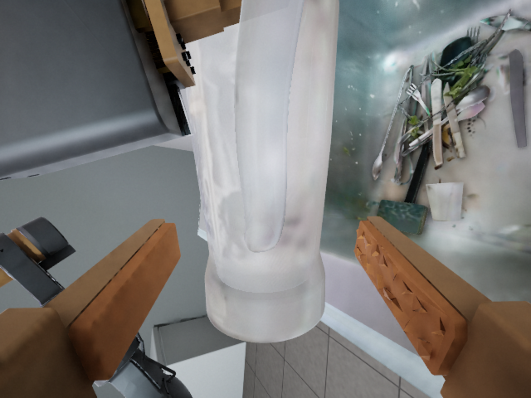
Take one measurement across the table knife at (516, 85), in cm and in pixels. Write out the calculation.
Physical span ≈ 18.0 cm
Edge pixels: (515, 48), (519, 147)
Apparent span = √((519 - 515)² + (147 - 48)²) = 99 px
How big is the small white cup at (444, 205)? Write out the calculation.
Physical span ≈ 7.5 cm
Edge pixels: (444, 183), (444, 221)
Apparent span = 221 - 183 = 38 px
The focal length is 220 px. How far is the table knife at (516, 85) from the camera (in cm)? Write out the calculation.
Distance = focal length · physical span / apparent span = 220 · 18.0 / 99 = 40.0 cm
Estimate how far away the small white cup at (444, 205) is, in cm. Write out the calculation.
Distance = focal length · physical span / apparent span = 220 · 7.5 / 38 = 43.4 cm
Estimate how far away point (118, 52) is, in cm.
8.7
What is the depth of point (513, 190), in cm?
39.2
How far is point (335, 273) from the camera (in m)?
0.357
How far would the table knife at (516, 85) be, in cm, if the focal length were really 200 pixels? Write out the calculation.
Distance = focal length · physical span / apparent span = 200 · 18.0 / 99 = 36.4 cm
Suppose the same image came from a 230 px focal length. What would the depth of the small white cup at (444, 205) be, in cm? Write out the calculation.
Distance = focal length · physical span / apparent span = 230 · 7.5 / 38 = 45.4 cm
